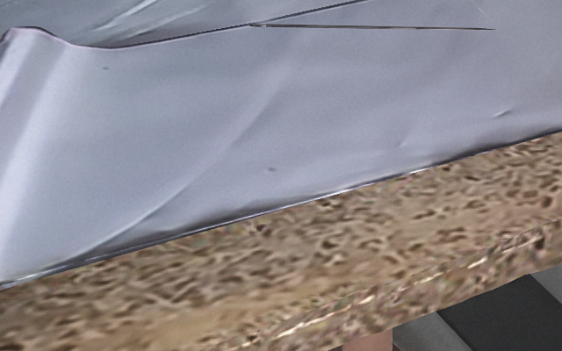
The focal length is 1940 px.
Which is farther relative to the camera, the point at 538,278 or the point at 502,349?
the point at 538,278

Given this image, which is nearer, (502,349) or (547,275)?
(502,349)

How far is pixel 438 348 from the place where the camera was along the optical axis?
2403 millimetres

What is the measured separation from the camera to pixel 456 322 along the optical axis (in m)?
2.418

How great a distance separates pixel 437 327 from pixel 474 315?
0.161 ft

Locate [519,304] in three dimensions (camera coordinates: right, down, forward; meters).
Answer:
(0.301, 0.162, 2.453)

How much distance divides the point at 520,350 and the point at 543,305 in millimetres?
108

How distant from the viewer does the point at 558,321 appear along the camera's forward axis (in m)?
2.416

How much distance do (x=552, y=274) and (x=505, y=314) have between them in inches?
5.05

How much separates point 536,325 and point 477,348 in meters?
0.092

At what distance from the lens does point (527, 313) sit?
243.3 centimetres

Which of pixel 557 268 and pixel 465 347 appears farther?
pixel 557 268

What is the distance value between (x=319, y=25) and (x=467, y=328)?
92.1 cm

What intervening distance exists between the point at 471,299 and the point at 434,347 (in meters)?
0.092

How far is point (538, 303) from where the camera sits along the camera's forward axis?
245.4 centimetres

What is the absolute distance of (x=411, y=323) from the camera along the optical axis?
245.9 cm

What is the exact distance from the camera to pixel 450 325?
2420mm

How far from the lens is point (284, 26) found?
1563 millimetres

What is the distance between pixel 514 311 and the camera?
2.437 metres

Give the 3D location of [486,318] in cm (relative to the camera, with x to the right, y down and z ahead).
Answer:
(25.7, 17.8, 242.6)

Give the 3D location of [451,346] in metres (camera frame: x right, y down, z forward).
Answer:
(0.210, 0.210, 2.393)
